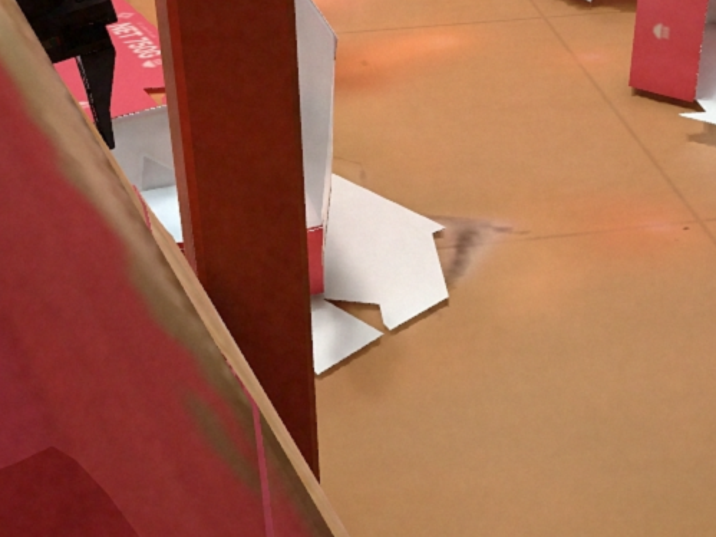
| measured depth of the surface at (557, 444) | 27.4 in. |
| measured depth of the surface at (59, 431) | 8.3 in. |
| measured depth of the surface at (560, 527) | 25.2 in. |
